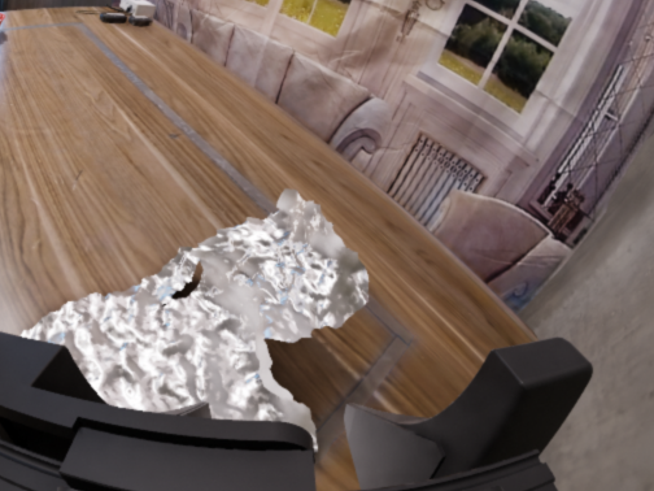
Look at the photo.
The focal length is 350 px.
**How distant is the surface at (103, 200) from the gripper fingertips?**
Approx. 309 mm

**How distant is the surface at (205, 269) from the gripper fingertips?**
Approx. 175 mm

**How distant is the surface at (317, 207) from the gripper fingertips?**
Approx. 139 mm

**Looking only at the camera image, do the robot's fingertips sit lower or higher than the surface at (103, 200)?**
Lower

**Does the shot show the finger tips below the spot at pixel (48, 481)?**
No

